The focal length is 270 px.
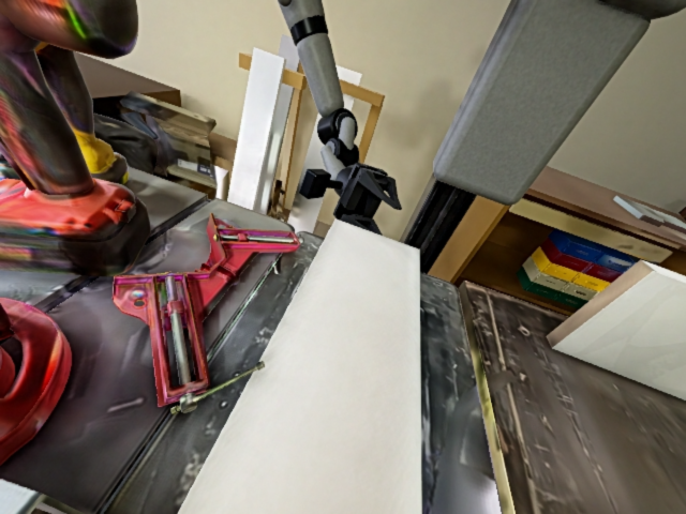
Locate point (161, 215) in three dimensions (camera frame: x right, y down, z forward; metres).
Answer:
(-0.212, -0.048, 0.319)

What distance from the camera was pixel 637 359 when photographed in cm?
30.3

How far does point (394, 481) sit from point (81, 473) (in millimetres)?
174

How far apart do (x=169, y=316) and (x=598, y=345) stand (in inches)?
16.99

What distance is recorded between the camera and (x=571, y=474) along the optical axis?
0.216 meters

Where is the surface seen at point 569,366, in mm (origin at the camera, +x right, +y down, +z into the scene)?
(255, 123, 307)

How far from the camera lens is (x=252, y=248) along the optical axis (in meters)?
0.303

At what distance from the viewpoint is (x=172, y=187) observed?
0.367 meters

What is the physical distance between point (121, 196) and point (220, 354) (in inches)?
6.85

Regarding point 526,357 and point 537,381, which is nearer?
point 537,381

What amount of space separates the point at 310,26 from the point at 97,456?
582 mm

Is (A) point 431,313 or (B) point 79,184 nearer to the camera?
(B) point 79,184

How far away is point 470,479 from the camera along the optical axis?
197 millimetres

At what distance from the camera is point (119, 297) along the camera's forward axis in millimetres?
202

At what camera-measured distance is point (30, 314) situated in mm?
184

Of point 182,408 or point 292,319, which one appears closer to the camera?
point 182,408

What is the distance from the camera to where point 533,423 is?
0.793 feet
